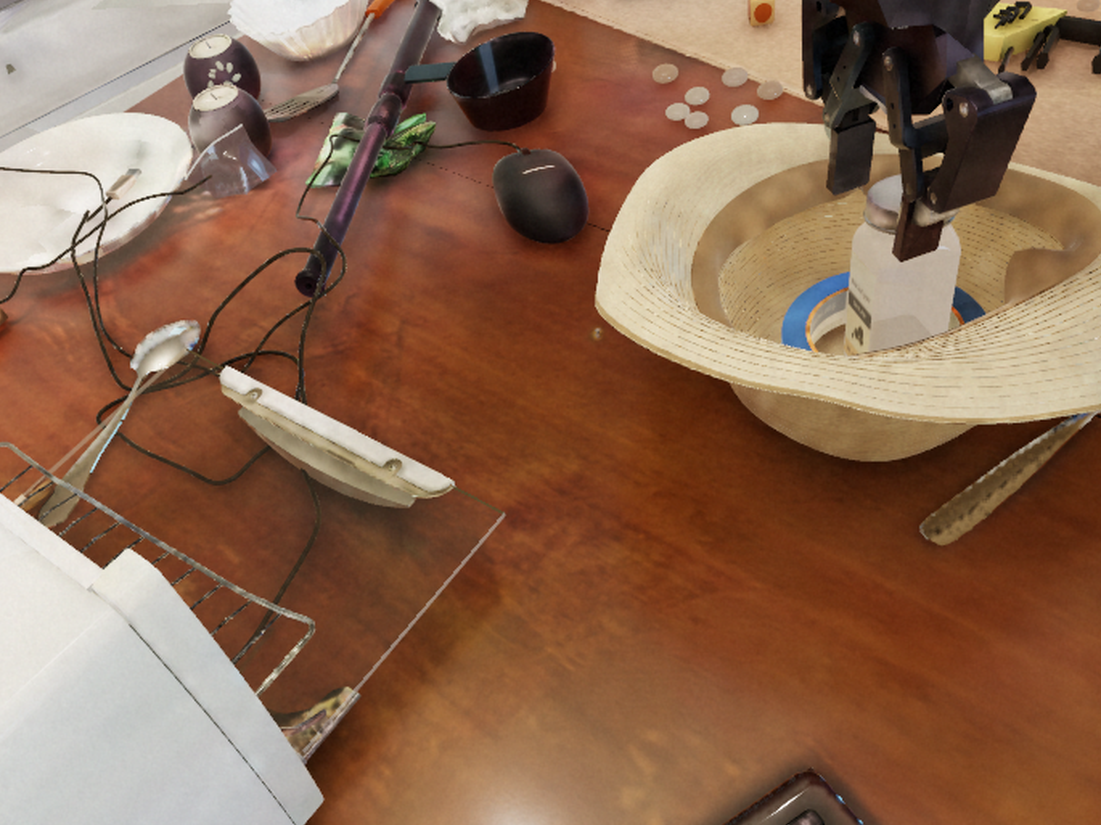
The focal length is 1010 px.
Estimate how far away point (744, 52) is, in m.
0.847
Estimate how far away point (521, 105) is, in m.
0.815
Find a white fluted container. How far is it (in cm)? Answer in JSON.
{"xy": [322, 18], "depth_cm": 92.5}
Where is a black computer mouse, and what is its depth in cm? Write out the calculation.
Position in the image: (537, 182)
Edge pixels: (503, 215), (579, 177)
Apparent span = sqrt((579 - 503)^2 + (215 - 177)^2) = 85 px
Physical span: about 6.2 cm
Depth = focal length * physical span / apparent span = 1010 * 6.2 / 85 = 73.7 cm
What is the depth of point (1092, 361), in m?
0.427
